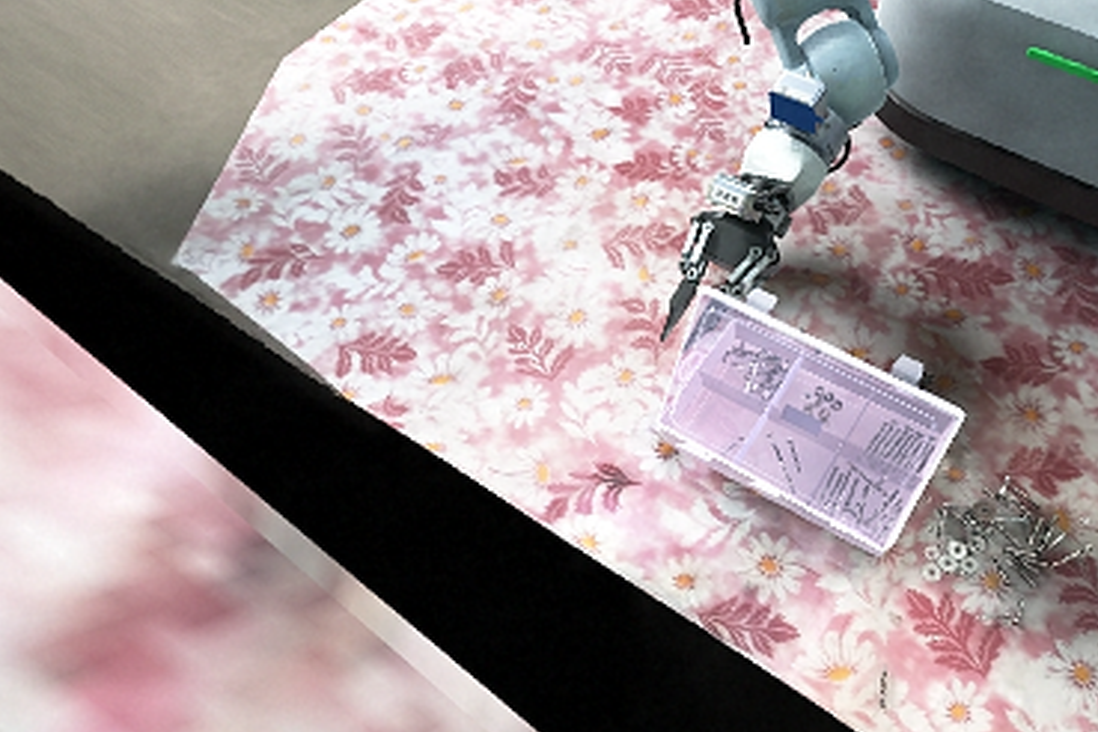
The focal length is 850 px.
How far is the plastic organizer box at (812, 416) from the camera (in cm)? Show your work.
Real size: about 23.9 cm
Opposite edges: (681, 351), (931, 476)
Size in the image = sqrt((931 - 681)^2 + (476 - 351)^2) = 280 px
Depth = focal length * real size / size in the image = 850 * 23.9 / 280 = 72.6 cm
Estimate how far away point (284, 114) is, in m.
1.176
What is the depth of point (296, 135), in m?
1.151
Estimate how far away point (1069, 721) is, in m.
0.704
